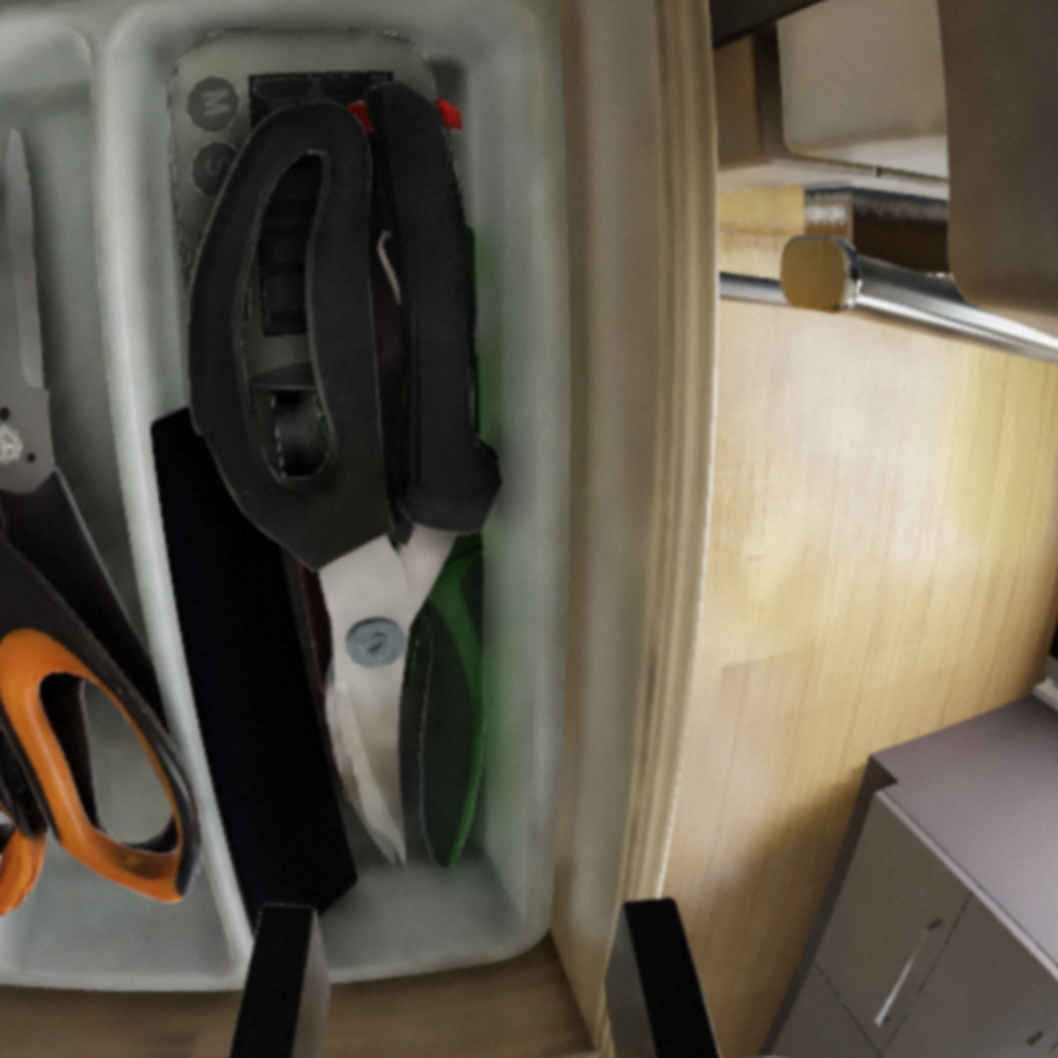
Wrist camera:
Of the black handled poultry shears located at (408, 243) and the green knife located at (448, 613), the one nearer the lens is the black handled poultry shears.
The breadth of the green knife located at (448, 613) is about 0.019 m.
